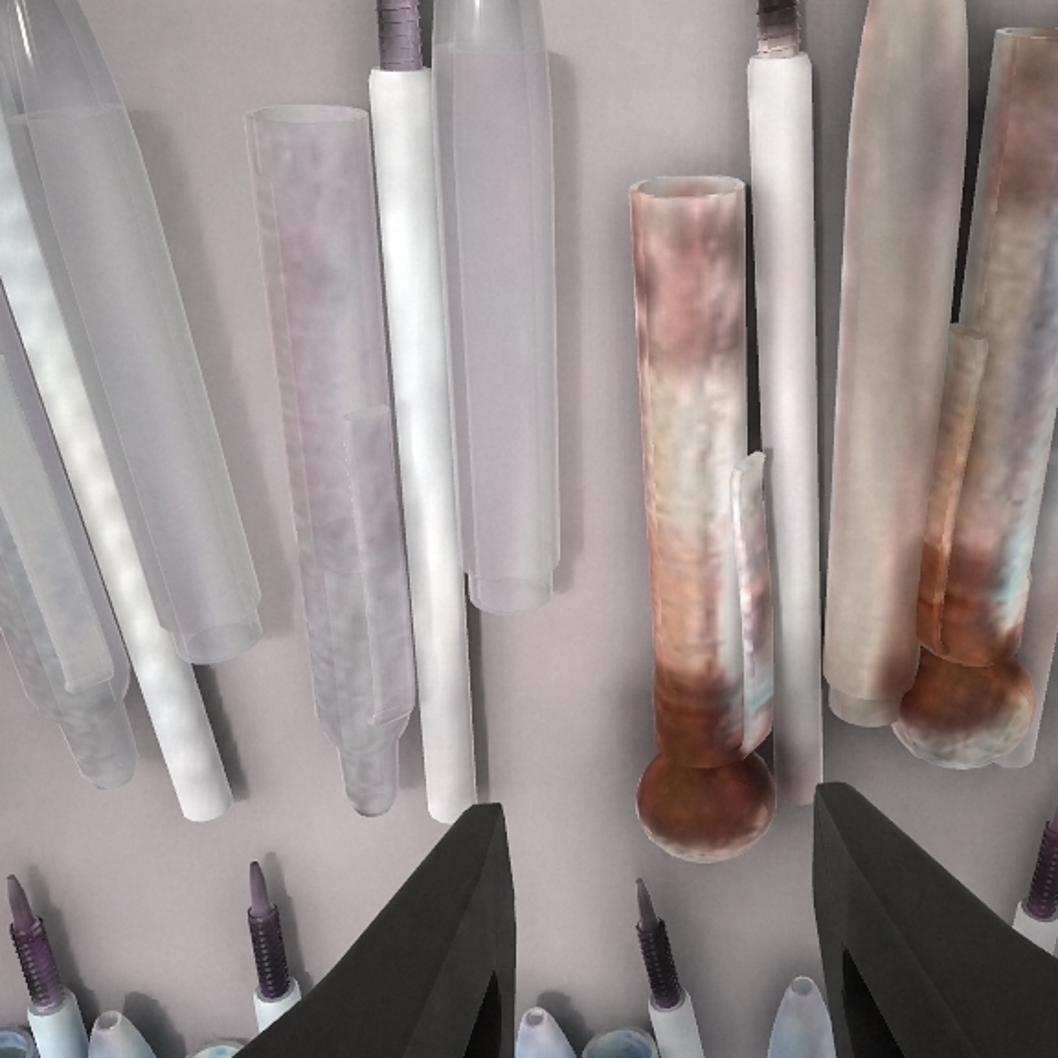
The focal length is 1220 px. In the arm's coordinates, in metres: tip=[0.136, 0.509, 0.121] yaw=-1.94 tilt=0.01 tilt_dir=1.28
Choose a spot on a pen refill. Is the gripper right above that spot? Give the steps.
Pen refill: pixel (796, 682)
Spot straight below the gripper: (649, 634)
Offset right in the picture: about 0.017 m
Offset up in the picture: about -0.004 m
Picture right, in the arm's axes = (cos(yaw), sin(yaw)) = (cos(-1.94), sin(-1.94)) = (-0.361, -0.933)
Picture up, in the arm's axes = (-sin(yaw), cos(yaw)) = (0.933, -0.361)
Move = offset right * picture right + offset up * picture up = 0.017 * (-0.361, -0.933) + (-0.004) * (0.933, -0.361) = (-0.010, -0.014) m
New position = tip + move = (0.136, 0.509) + (-0.010, -0.014) = (0.126, 0.495) m
Distance to move = sqrt((-0.010)^2 + (-0.014)^2) = 0.017 m
Lined up (within 0.02 m)? 0.017 < 0.02, so yes
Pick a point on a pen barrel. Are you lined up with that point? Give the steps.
Pen barrel: pixel (96, 226)
Spot straight below the gripper: (649, 634)
Offset right in the picture: about -0.047 m
Offset up in the picture: about 0.053 m
Picture right, in the arm's axes = (cos(yaw), sin(yaw)) = (cos(-1.94), sin(-1.94)) = (-0.361, -0.933)
Picture up, in the arm's axes = (-sin(yaw), cos(yaw)) = (0.933, -0.361)
Move = offset right * picture right + offset up * picture up = -0.047 * (-0.361, -0.933) + 0.053 * (0.933, -0.361) = (0.066, 0.025) m
New position = tip + move = (0.136, 0.509) + (0.066, 0.025) = (0.202, 0.534) m
Distance to move = sqrt(0.066^2 + 0.025^2) = 0.071 m
Lined up (within 0.02 m)? 0.071 >= 0.02, so no
